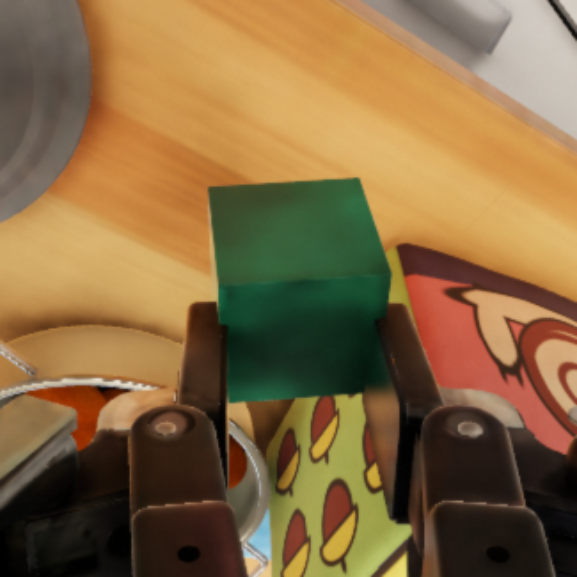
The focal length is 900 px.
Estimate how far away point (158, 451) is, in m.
0.117
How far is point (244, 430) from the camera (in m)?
0.237
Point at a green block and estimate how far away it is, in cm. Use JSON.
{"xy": [299, 265], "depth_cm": 15.2}
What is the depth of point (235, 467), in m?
0.263
